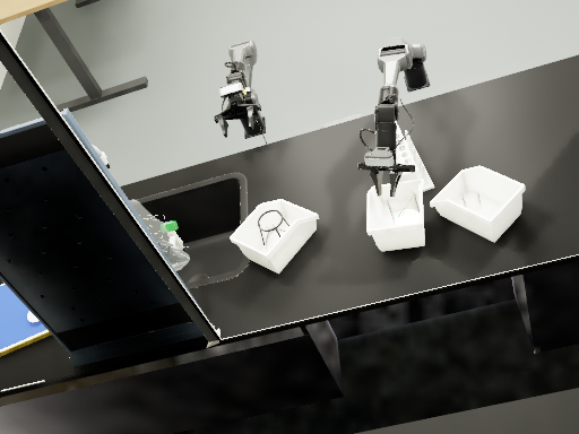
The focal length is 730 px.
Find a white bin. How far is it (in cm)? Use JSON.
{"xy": [493, 225], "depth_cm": 195.6}
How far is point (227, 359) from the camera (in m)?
2.43
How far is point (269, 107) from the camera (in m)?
3.92
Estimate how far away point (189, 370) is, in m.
2.46
